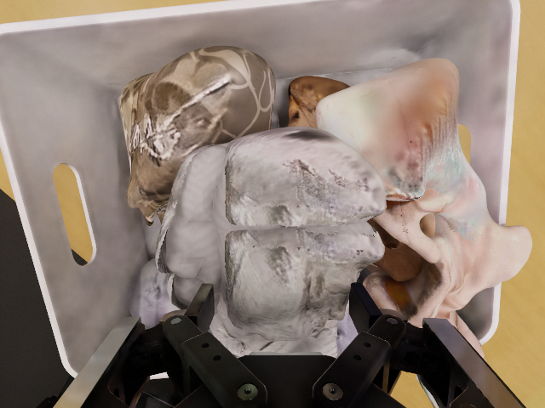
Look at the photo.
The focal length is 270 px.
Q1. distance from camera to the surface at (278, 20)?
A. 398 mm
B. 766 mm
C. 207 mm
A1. C

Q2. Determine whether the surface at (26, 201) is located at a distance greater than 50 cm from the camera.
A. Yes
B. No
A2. B

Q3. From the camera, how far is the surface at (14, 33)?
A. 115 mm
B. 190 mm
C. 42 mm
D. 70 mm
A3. B

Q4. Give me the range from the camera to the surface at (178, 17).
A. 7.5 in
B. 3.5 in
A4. A

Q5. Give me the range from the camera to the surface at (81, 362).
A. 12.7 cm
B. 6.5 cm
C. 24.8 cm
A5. C

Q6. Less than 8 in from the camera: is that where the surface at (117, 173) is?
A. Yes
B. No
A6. B

